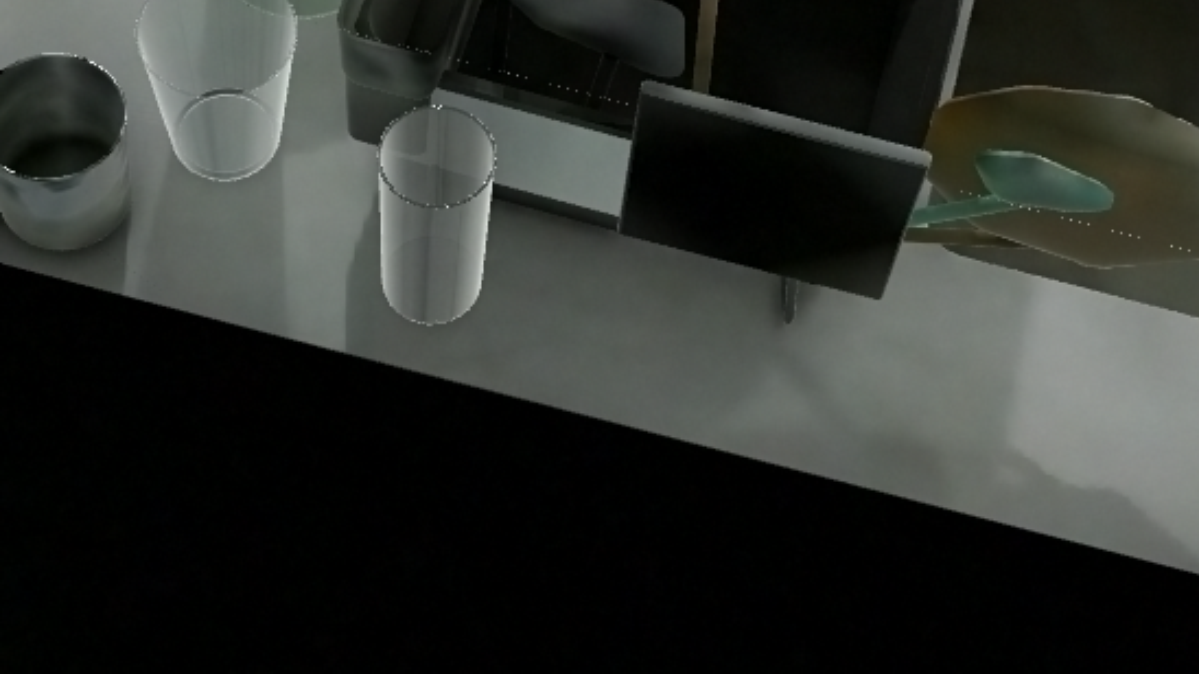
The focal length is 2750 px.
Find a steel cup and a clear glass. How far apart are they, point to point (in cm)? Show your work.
Steel cup: pixel (71, 154), depth ≈ 135.6 cm
Clear glass: pixel (202, 42), depth ≈ 134.9 cm
Difference in the image plane ≈ 8.6 cm
Depth difference = 135.6 - 134.9 = 0.7 cm
Total distance = √(difference in the image plane² + depth difference²) = √(8.6² + 0.7²) = 8.6 cm
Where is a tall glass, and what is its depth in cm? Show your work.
Position in the image: (432, 246)
Edge pixels: (380, 214), (487, 214)
Size in pixels = 487 - 380 = 107 px
Real size ≈ 4.9 cm
Depth = focal length · real size / size in pixels = 2750 · 4.9 / 107 = 125.9 cm
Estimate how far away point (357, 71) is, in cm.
124.2
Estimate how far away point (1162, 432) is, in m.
1.36
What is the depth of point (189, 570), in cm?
167.5
